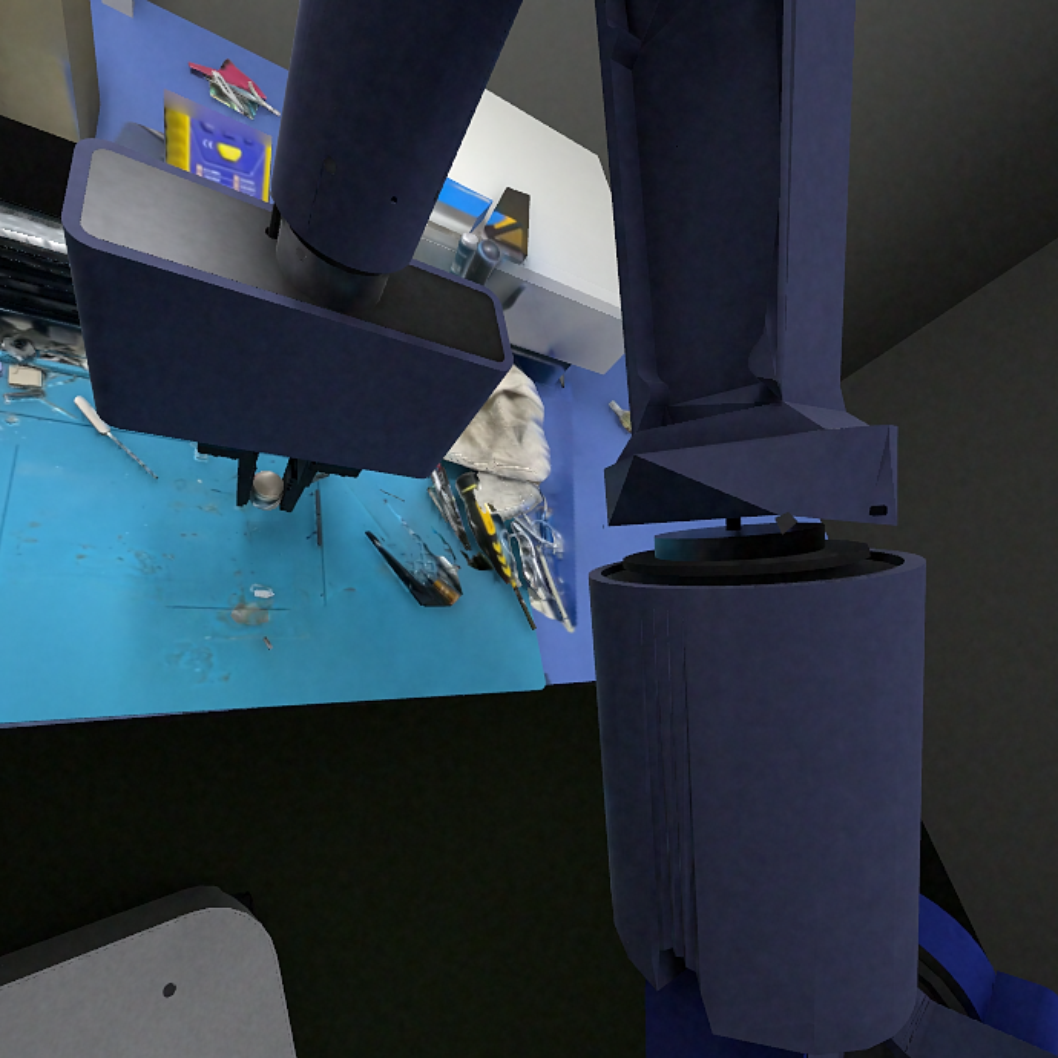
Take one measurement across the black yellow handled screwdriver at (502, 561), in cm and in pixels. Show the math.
True size ≈ 12.9 cm
Opposite edges: (463, 474), (534, 630)
Apparent size = sqrt((534 - 463)^2 + (630 - 474)^2) = 171 px
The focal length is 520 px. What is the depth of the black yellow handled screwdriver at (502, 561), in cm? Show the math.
Distance = focal length * true size / apparent size = 520 * 12.9 / 171 = 39.2 cm
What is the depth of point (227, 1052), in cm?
54.2
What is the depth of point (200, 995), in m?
0.549
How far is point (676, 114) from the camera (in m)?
0.105
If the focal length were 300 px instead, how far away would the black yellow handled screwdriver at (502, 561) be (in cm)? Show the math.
Distance = focal length * true size / apparent size = 300 * 12.9 / 171 = 22.6 cm
